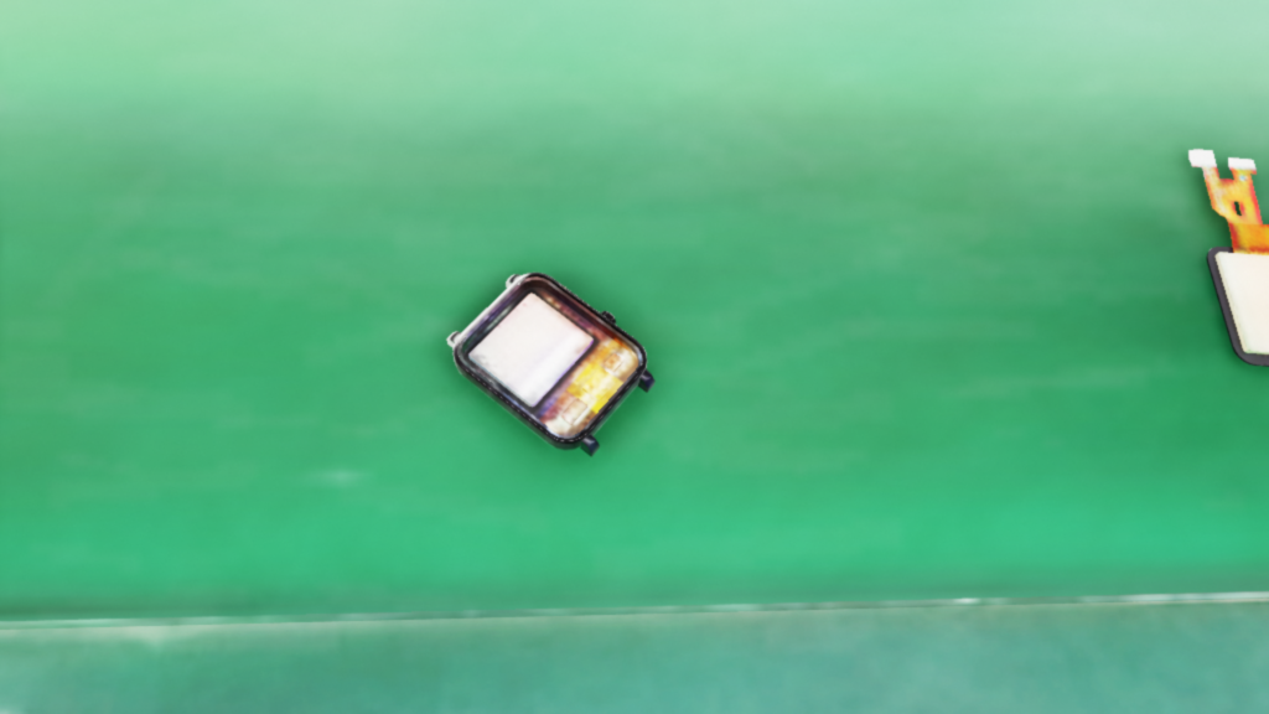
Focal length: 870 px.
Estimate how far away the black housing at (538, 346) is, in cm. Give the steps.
Physical size ~ 4.6 cm
Edge pixels: (488, 306), (616, 408)
Apparent size = sqrt((616 - 488)**2 + (408 - 306)**2) = 164 px
Depth = focal length * physical size / apparent size = 870 * 4.6 / 164 = 24.4 cm
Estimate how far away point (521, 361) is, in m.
0.237
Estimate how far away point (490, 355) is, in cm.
23.7
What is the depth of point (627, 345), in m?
0.241
